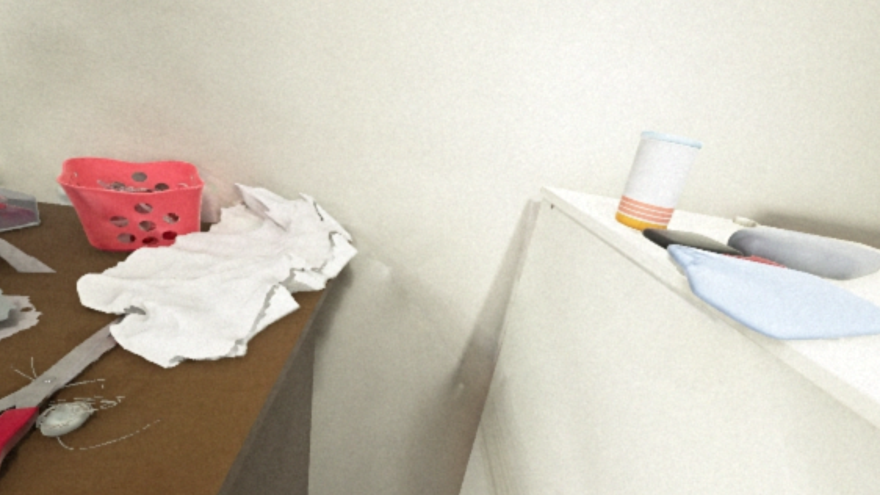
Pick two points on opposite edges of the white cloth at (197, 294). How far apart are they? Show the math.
True size: about 29.6 cm
Endpoints: (117, 343), (328, 215)
Apparent size = sqrt((328 - 117)^2 + (343 - 215)^2) = 247 px
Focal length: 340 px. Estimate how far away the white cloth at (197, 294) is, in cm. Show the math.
Depth = focal length * true size / apparent size = 340 * 29.6 / 247 = 40.7 cm
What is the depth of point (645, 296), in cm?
33.7
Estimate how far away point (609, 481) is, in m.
0.355
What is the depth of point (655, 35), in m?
0.563
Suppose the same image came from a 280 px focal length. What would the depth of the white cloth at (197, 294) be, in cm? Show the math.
Depth = focal length * true size / apparent size = 280 * 29.6 / 247 = 33.6 cm
